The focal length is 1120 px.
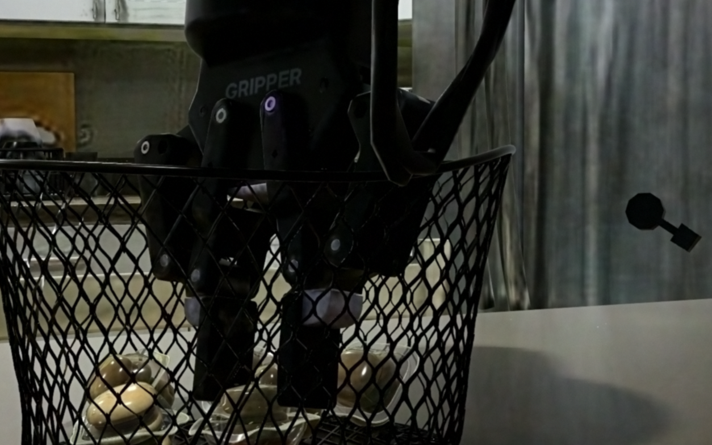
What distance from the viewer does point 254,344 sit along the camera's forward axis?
1.110 ft

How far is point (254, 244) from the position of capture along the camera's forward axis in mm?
408

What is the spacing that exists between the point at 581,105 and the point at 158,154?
33.78 inches

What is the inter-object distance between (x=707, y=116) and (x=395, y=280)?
13.07 inches

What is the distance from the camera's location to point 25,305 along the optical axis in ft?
1.342

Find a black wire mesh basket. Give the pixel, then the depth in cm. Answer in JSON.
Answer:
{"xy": [405, 437], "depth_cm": 42.3}

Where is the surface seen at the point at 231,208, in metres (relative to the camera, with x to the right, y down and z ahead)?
(-0.044, -0.005, 0.399)

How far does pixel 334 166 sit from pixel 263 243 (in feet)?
0.159

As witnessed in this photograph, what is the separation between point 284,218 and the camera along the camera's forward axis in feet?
1.217

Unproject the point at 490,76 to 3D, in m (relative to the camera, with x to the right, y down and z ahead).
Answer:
(0.153, -0.166, 1.270)

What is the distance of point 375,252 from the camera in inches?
13.44

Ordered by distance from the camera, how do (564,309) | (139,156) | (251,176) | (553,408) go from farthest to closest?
(564,309), (553,408), (139,156), (251,176)

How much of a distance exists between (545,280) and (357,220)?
0.974m

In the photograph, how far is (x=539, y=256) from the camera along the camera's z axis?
1.307 m

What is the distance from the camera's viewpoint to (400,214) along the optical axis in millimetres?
358

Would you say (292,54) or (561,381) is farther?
(561,381)

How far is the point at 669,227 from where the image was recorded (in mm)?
302

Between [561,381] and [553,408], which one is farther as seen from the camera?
[561,381]
